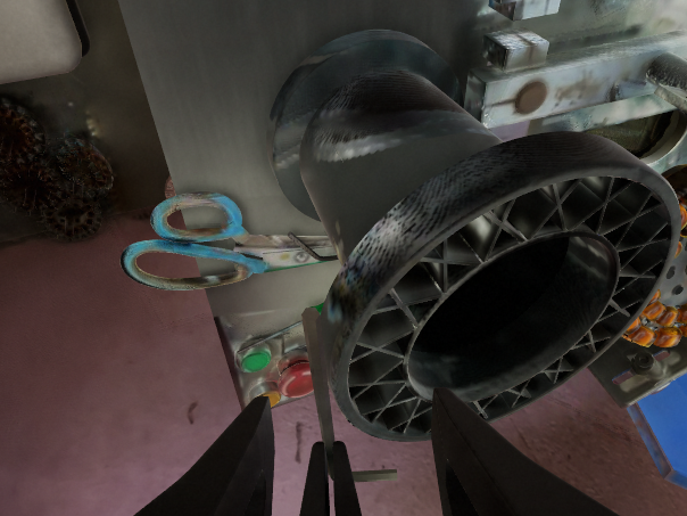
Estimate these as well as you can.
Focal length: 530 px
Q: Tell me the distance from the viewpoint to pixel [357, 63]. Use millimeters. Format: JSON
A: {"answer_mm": 290}
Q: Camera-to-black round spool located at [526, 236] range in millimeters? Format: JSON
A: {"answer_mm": 190}
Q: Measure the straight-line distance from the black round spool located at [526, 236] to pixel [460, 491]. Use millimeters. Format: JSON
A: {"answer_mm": 113}
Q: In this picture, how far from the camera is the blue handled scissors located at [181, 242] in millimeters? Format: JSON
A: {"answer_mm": 346}
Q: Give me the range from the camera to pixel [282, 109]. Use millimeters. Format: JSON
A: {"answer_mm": 299}
